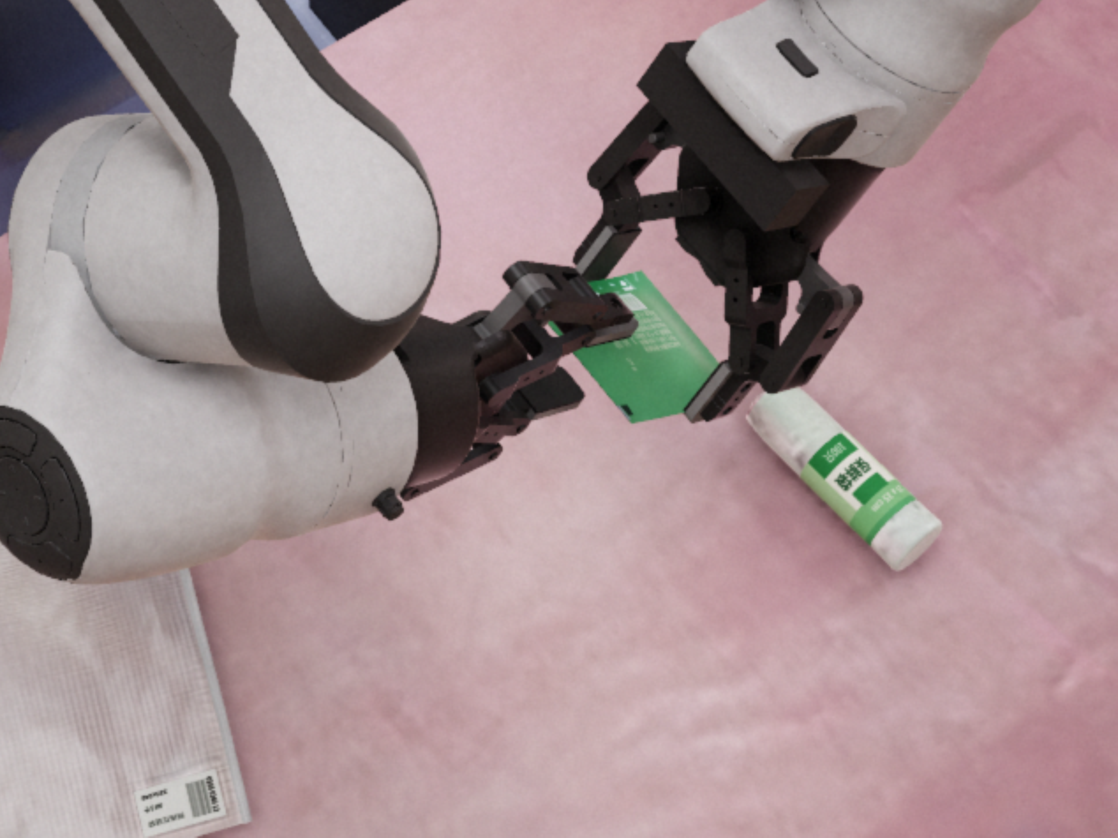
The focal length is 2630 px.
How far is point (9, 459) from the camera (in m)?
0.979
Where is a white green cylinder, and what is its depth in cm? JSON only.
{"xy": [884, 526], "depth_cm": 135.9}
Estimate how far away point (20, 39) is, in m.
1.588
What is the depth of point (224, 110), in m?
0.902
